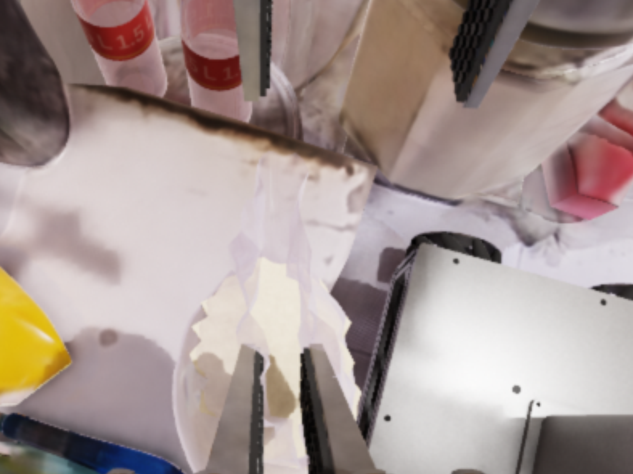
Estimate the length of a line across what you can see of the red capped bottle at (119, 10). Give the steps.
Physical span ≈ 8.5 cm
Endpoints: (80, 23), (149, 1)
Apparent span = √((149 - 80)² + (23 - 1)²) = 72 px
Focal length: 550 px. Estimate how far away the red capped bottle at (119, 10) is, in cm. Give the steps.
Depth = focal length · physical span / apparent span = 550 · 8.5 / 72 = 64.9 cm
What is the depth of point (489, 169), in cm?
104.8
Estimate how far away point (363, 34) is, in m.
0.921
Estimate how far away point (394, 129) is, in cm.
103.1
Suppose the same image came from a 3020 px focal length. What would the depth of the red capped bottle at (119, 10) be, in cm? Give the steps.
Depth = focal length · physical span / apparent span = 3020 · 8.5 / 72 = 356.5 cm
